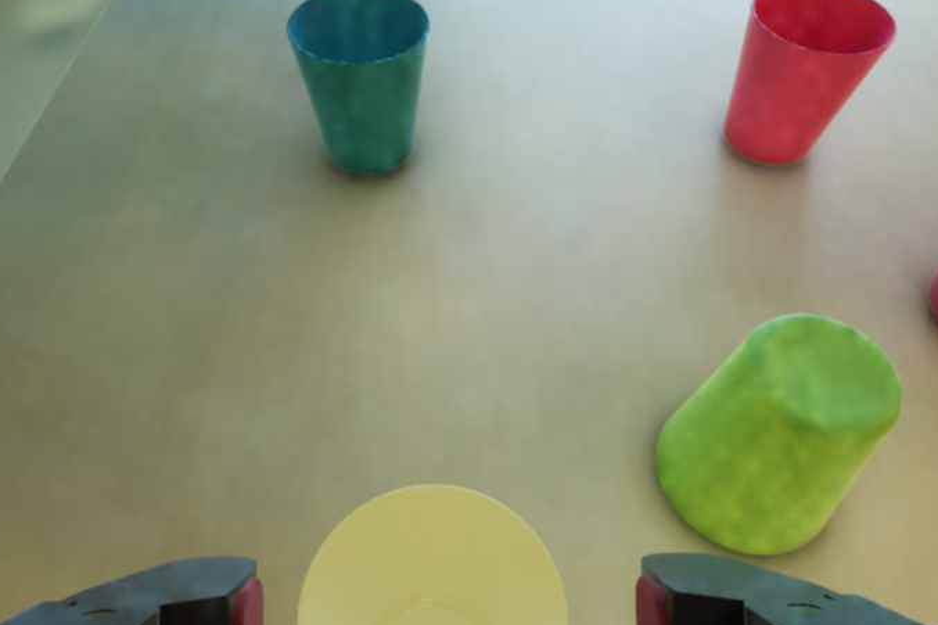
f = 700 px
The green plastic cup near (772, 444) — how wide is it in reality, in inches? 2.5 inches
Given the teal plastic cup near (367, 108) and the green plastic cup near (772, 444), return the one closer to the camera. the green plastic cup
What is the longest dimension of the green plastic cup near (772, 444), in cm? 10.1 centimeters
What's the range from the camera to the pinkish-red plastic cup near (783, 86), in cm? 38.4 centimeters
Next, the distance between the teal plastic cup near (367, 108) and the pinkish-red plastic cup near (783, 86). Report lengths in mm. 229 millimeters
